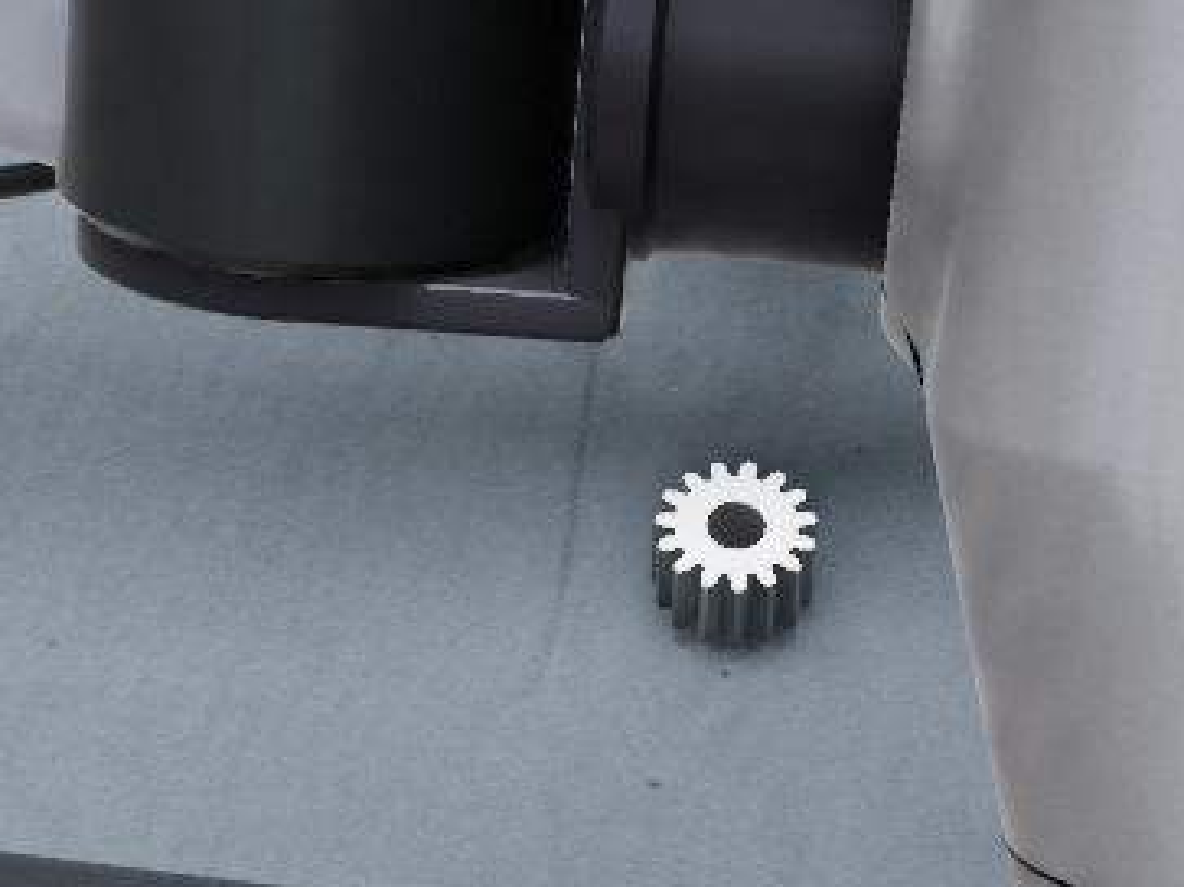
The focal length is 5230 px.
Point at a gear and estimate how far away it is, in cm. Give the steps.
Pixel: (719, 529)
Endpoints: (735, 476), (735, 648)
Size in pixels = 648 - 476 = 172 px
True size ≈ 4.5 cm
Distance = focal length × true size / size in pixels = 5230 × 4.5 / 172 = 136.8 cm
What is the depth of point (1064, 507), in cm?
80.8
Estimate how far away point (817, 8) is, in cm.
84.6
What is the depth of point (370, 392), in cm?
140.6
